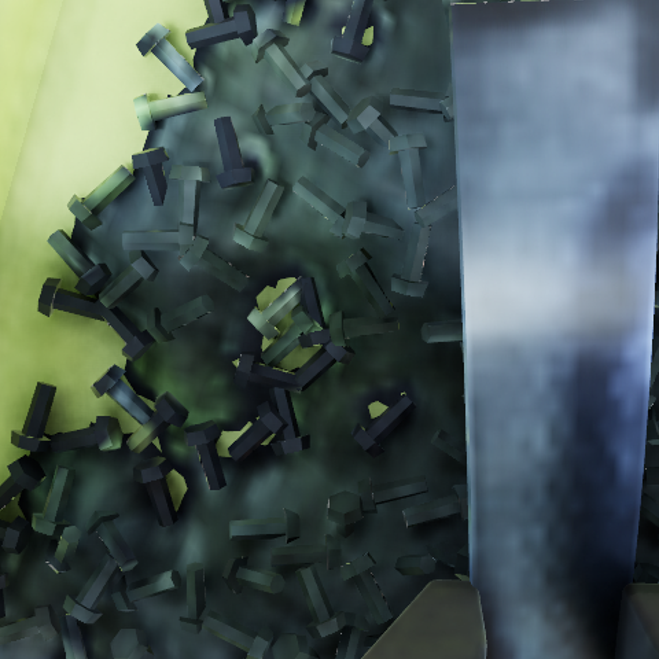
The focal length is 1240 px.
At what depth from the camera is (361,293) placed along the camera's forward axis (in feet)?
0.406

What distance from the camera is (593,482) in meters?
0.099

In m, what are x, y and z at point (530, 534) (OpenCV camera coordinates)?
(0.016, 0.017, 0.100)

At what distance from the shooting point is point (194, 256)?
0.122m

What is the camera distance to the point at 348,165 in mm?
120

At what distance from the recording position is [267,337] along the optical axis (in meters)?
0.125

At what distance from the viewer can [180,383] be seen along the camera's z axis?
0.128m

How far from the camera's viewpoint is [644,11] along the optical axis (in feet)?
0.300

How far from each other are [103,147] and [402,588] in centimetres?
5.4

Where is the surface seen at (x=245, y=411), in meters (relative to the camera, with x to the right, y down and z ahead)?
(-0.009, 0.008, 0.129)

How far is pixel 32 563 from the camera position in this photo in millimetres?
132

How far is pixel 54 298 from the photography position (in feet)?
0.417

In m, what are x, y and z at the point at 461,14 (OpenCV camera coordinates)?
(0.010, -0.023, 0.091)

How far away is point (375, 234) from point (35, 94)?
0.122 ft

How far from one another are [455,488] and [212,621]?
2.8 cm

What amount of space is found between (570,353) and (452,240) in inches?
1.04
